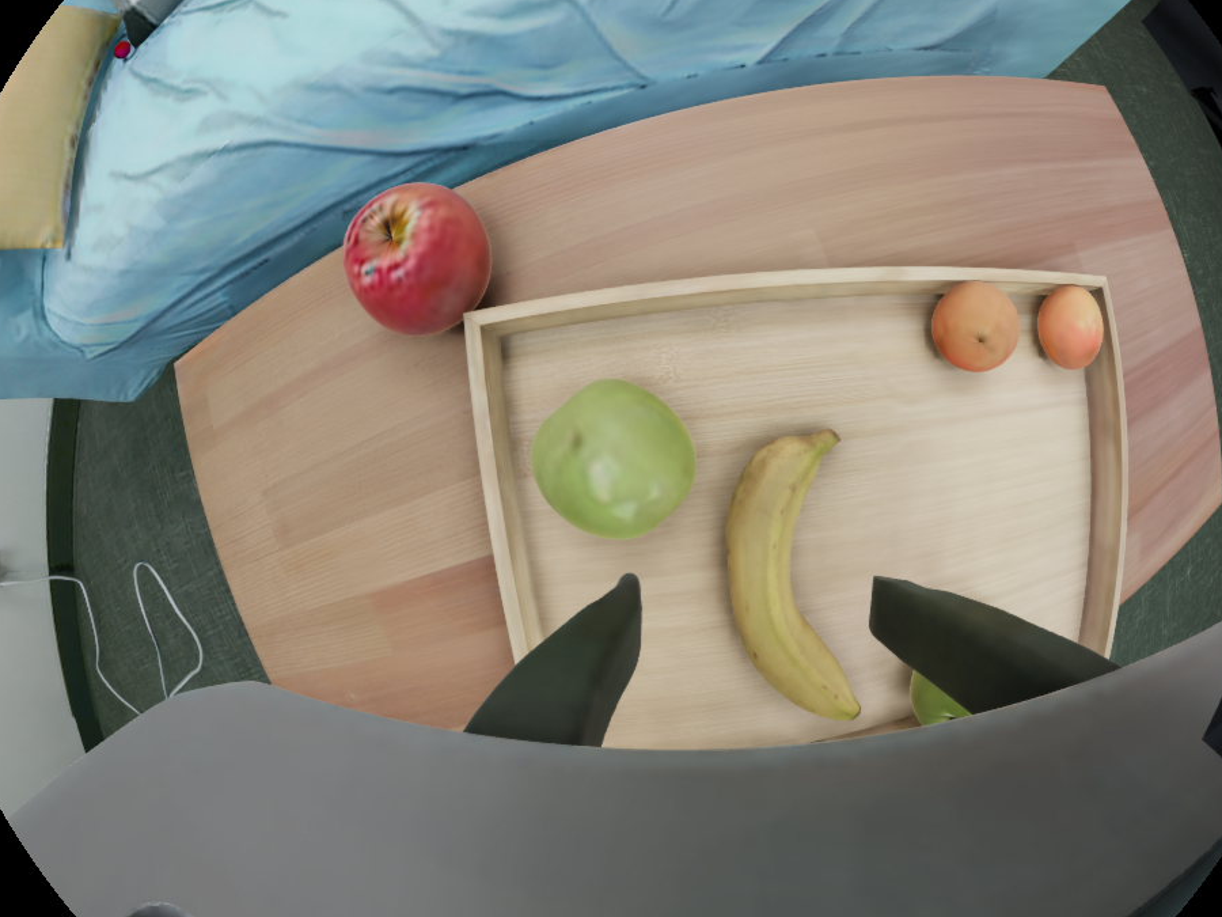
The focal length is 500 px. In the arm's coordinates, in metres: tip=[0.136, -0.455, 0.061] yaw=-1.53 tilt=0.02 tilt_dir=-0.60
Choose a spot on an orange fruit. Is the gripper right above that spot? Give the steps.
Orange fruit: pixel (966, 319)
Where the gripper would land: (711, 523)
Gap right in the picture ≈ 0.135 m
Gap up in the picture ≈ 0.112 m
Picture right, in the arm's axes = (cos(yaw), sin(yaw)) = (cos(-1.53), sin(-1.53)) = (0.041, -0.999)
Picture up, in the arm's axes = (-sin(yaw), cos(yaw)) = (0.999, 0.041)
Move = gap right * picture right + gap up * picture up = 0.135 * (0.041, -0.999) + 0.112 * (0.999, 0.041) = (0.117, -0.130) m
New position = tip + move = (0.136, -0.455) + (0.117, -0.130) = (0.253, -0.585) m
Length of the move = sqrt(0.117^2 + (-0.130)^2) = 0.175 m
Lined up (within 0.02 m)? 0.175 >= 0.02, so no
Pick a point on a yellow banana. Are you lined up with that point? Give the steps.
Yellow banana: pixel (751, 544)
Where the gripper would land: (711, 523)
Gap right in the picture ≈ 0.015 m
Gap up in the picture ≈ -0.004 m
Picture right, in the arm's axes = (cos(yaw), sin(yaw)) = (cos(-1.53), sin(-1.53)) = (0.041, -0.999)
Picture up, in the arm's axes = (-sin(yaw), cos(yaw)) = (0.999, 0.041)
Move = gap right * picture right + gap up * picture up = 0.015 * (0.041, -0.999) + (-0.004) * (0.999, 0.041) = (-0.003, -0.015) m
New position = tip + move = (0.136, -0.455) + (-0.003, -0.015) = (0.133, -0.470) m
Length of the move = sqrt((-0.003)^2 + (-0.015)^2) = 0.015 m
Lined up (within 0.02 m)? 0.015 < 0.02, so yes
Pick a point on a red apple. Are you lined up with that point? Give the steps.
Red apple: pixel (401, 264)
Where the gripper would land: (711, 523)
Gap right in the picture ≈ -0.144 m
Gap up in the picture ≈ 0.124 m
Picture right, in the arm's axes = (cos(yaw), sin(yaw)) = (cos(-1.53), sin(-1.53)) = (0.041, -0.999)
Picture up, in the arm's axes = (-sin(yaw), cos(yaw)) = (0.999, 0.041)
Move = gap right * picture right + gap up * picture up = -0.144 * (0.041, -0.999) + 0.124 * (0.999, 0.041) = (0.118, 0.149) m
New position = tip + move = (0.136, -0.455) + (0.118, 0.149) = (0.254, -0.306) m
Length of the move = sqrt(0.118^2 + 0.149^2) = 0.190 m
Lined up (within 0.02 m)? 0.190 >= 0.02, so no
